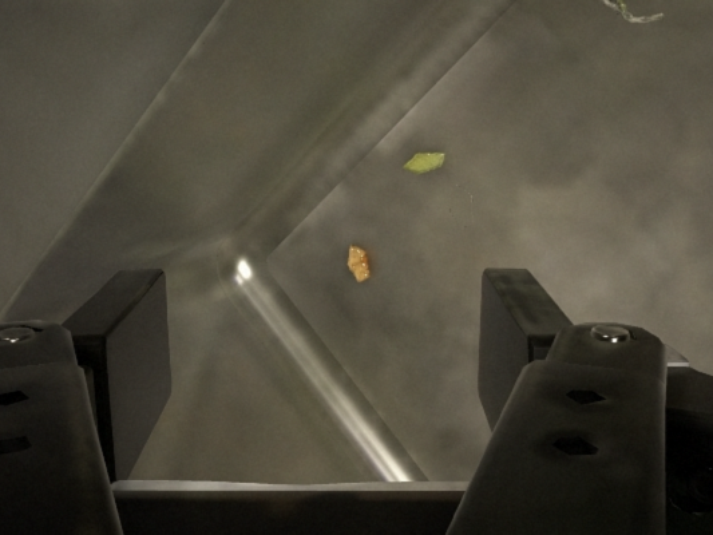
(1) how much further is the point at (423, 466) than the point at (178, 95) from the cam
Options: 11.7 in | 7.2 in
Solution: 7.2 in
(2) how much further is the leaf food scrap near (427, 161) than the point at (230, 107) from the cam
Options: 1.3 in | 3.7 in | 2.6 in | 1.8 in
Solution: 3.7 in
(3) how much further is the point at (348, 199) than the point at (36, 71) from the cam
Options: 5.6 in | 1.9 in | 3.2 in | 1.1 in
Solution: 5.6 in
(4) how much further is the food crumb near (356, 268) than the point at (325, 506) from the cam
Options: 23.7 in | 35.9 in | 15.6 in
Solution: 15.6 in
